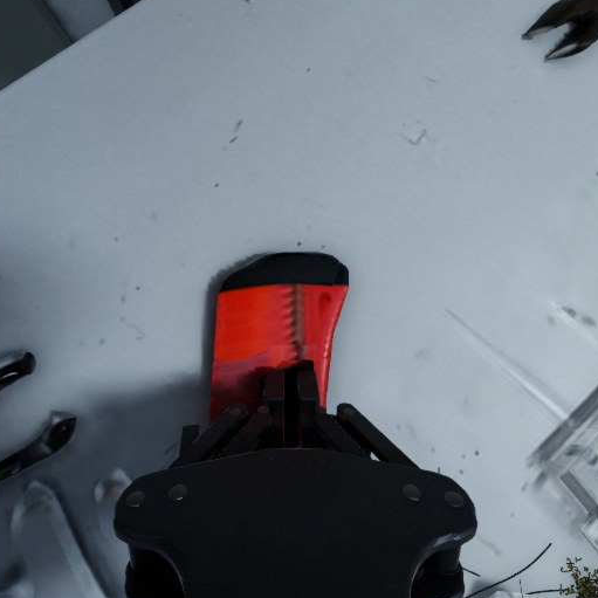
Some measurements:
The surface at x=315, y=392 sits 145mm from the camera.
Between the surface at x=538, y=21 and the surface at x=563, y=479, the one lying at greater depth is the surface at x=538, y=21.
The surface at x=109, y=7 is at a depth of 295mm.
The range from the camera to the surface at x=577, y=495 is 185mm.
The surface at x=555, y=22 and the surface at x=315, y=392 sit about 253mm from each other.
The surface at x=577, y=495 and the surface at x=538, y=21 are 262mm apart.
As for the surface at x=555, y=22 and the surface at x=335, y=454, the farther away is the surface at x=555, y=22.
The surface at x=335, y=454 and the surface at x=109, y=7 sit about 390mm from each other.
